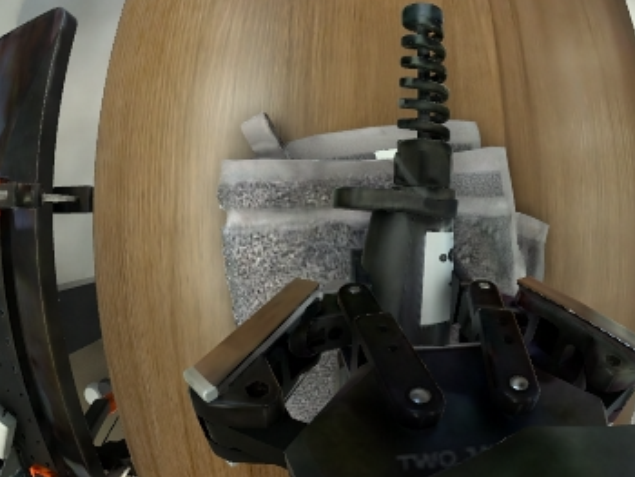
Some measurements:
**Question:** How far into the scene is the white charger @ (6, 418), counting from the camera in millimetres? Reply in plain English.
**Answer:** 206 mm from the camera.

**Question:** Which is the more distant of the spot at (412, 321) and the spot at (530, 171)? Reply in plain English.
**Answer:** It's the spot at (530, 171).

**Question:** Compute the depth of the spot at (218, 115) in camera coordinates. Answer in millimetres. Reply in plain English.
**Answer:** About 209 mm.

**Question:** Using depth, how far is the spot at (218, 115) from the white charger @ (6, 418) in millimetres? Reply in plain English.
**Answer:** Straight line: 338 mm.

**Question:** Which is closer to the camera if you compare the spot at (421, 450) and the spot at (396, 269)? Reply in plain English.
**Answer:** The spot at (421, 450) is the nearer one.

